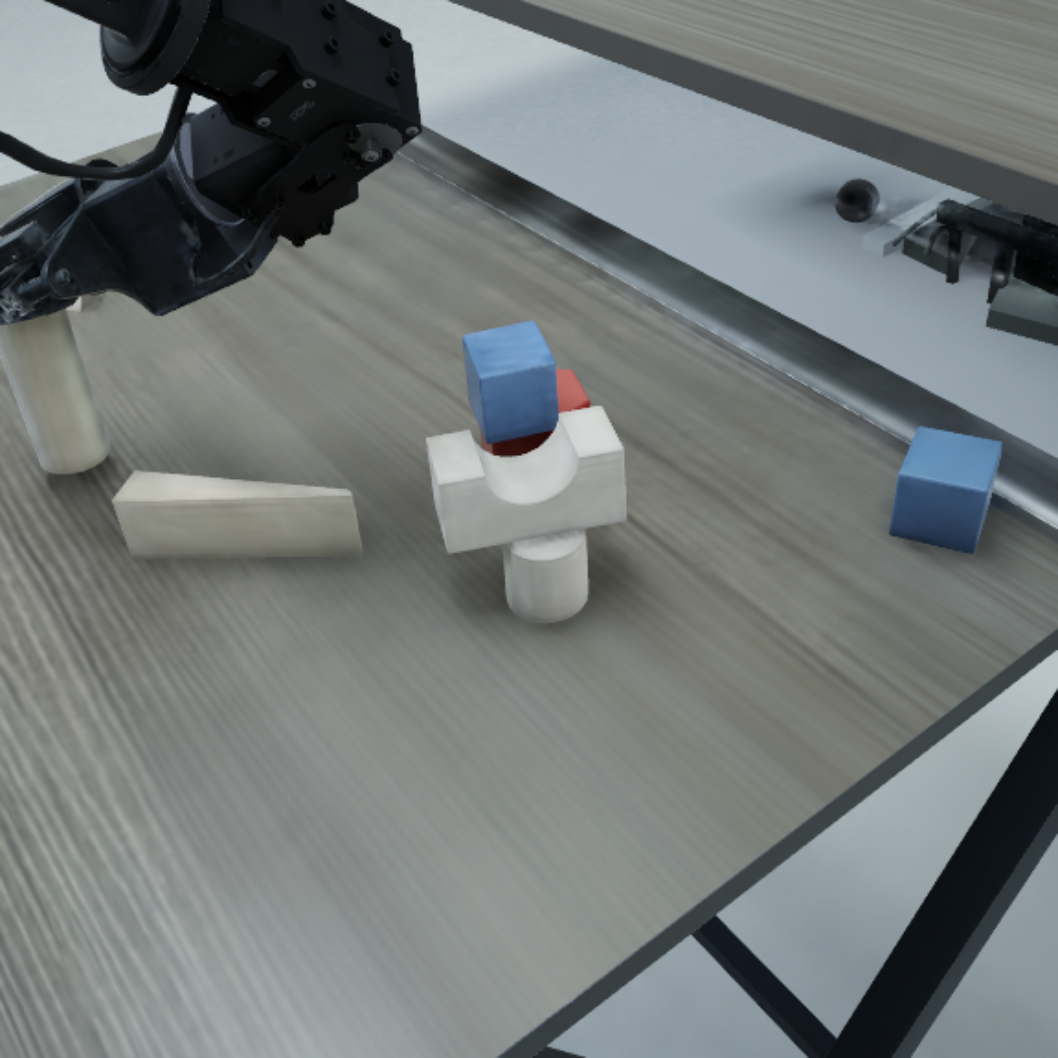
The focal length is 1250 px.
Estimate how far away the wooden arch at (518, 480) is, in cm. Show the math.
Actual size ≈ 6.3 cm
Edge pixels: (433, 496), (624, 461)
Apparent size = √((624 − 433)² + (496 − 461)²) = 194 px
Distance = focal length × actual size / apparent size = 1250 × 6.3 / 194 = 40.6 cm
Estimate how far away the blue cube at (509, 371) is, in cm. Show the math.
Actual size ≈ 4.1 cm
Edge pixels: (500, 327), (524, 436)
Apparent size = √((524 − 500)² + (436 − 327)²) = 112 px
Distance = focal length × actual size / apparent size = 1250 × 4.1 / 112 = 45.8 cm
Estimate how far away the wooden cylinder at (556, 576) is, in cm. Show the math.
Actual size ≈ 2.8 cm
Edge pixels: (505, 580), (587, 574)
Apparent size = √((587 − 505)² + (580 − 574)²) = 82 px
Distance = focal length × actual size / apparent size = 1250 × 2.8 / 82 = 42.7 cm
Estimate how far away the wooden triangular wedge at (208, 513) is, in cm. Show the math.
Actual size ≈ 9.1 cm
Edge pixels: (117, 515), (356, 511)
Apparent size = √((356 − 117)² + (515 − 511)²) = 239 px
Distance = focal length × actual size / apparent size = 1250 × 9.1 / 239 = 47.6 cm
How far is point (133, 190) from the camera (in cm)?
42.1
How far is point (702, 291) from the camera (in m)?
0.581
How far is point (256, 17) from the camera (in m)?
0.344
